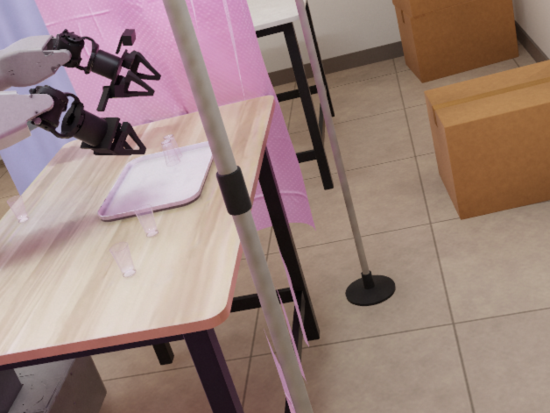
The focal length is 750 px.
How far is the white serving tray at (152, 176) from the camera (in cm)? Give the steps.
Real size: about 23.1 cm
Edges: (108, 193), (209, 170)
Size in pixels = sqrt((209 - 108)^2 + (193 - 170)^2) = 104 px
Depth = focal length * real size / size in pixels = 750 * 23.1 / 104 = 166.6 cm
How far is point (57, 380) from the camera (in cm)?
196.7
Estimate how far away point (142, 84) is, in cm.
175.5
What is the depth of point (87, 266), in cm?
136.7
